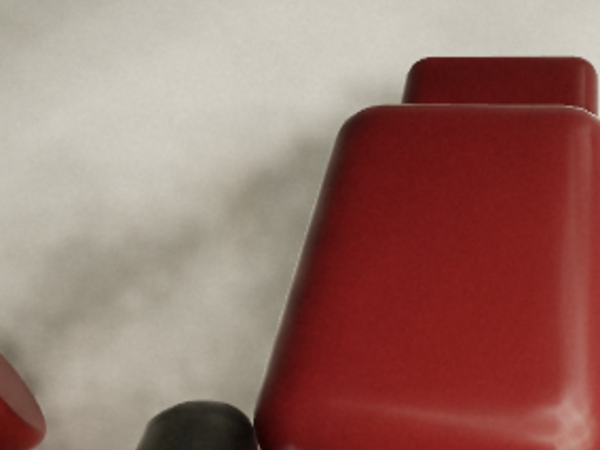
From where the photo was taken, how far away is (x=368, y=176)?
0.110 metres

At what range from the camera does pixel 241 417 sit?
0.320 ft

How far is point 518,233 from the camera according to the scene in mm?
97

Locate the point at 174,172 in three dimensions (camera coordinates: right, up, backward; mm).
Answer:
(-38, 16, -242)

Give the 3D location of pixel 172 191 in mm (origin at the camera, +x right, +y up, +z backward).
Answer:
(-38, 10, -239)

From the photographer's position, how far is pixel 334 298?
0.096m

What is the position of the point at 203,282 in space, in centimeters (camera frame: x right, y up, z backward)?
(-2.7, -1.7, -22.3)

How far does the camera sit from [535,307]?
0.088 m

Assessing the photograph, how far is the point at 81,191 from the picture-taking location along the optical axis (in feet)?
0.794

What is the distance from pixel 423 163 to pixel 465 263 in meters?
0.020

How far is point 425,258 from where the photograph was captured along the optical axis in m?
0.097

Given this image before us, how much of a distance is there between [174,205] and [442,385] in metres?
0.163

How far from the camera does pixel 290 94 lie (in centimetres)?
25.1

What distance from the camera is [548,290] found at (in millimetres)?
90
